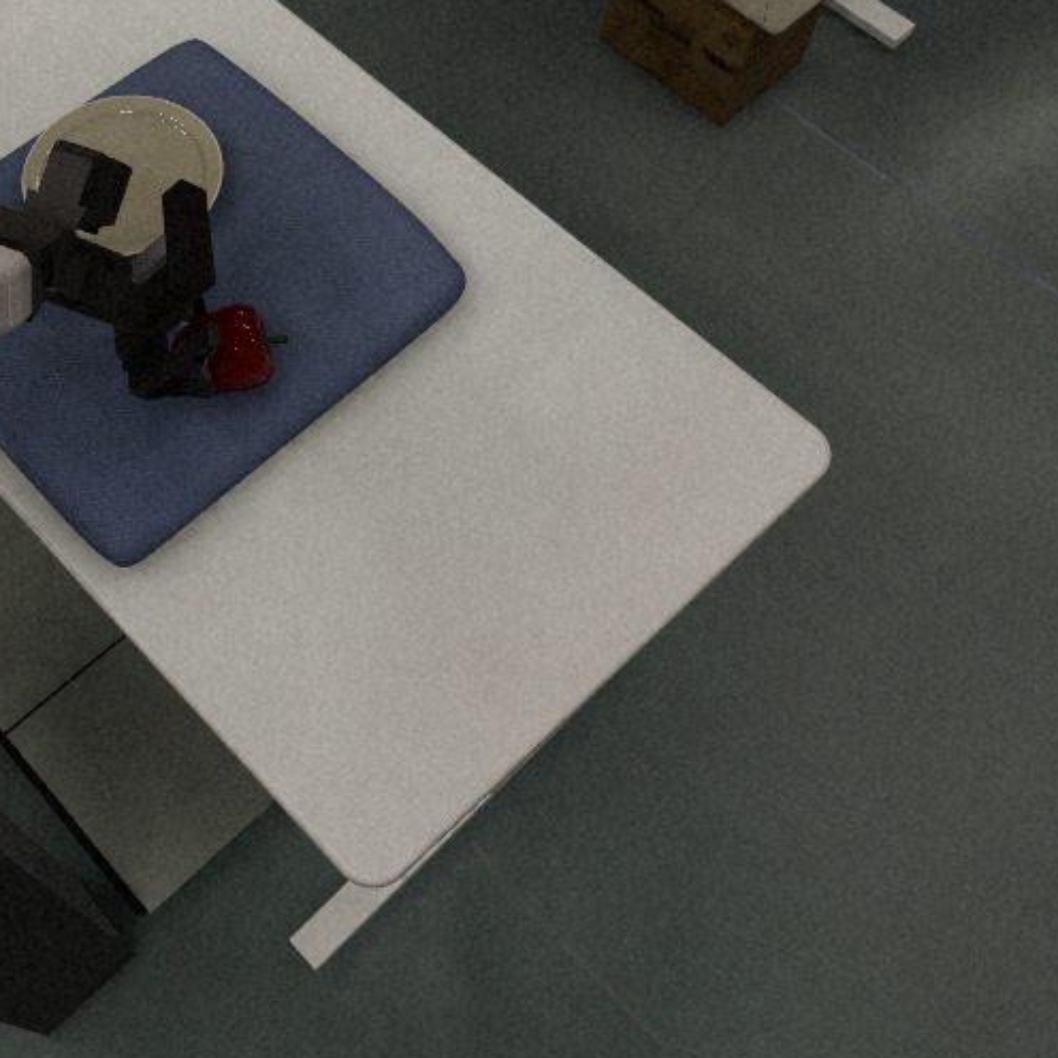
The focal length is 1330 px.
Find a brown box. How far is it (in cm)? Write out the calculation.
Position in the image: (692, 37)
Edge pixels: (608, 9), (795, 68)
Span in pixels = √((795 - 608)² + (68 - 9)²) = 196 px
Physical span ≈ 35.0 cm
Distance = focal length · physical span / span in pixels = 1330 · 35.0 / 196 = 237.5 cm
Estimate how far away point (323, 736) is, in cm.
109.6
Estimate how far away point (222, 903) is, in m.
1.73
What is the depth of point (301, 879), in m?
1.74
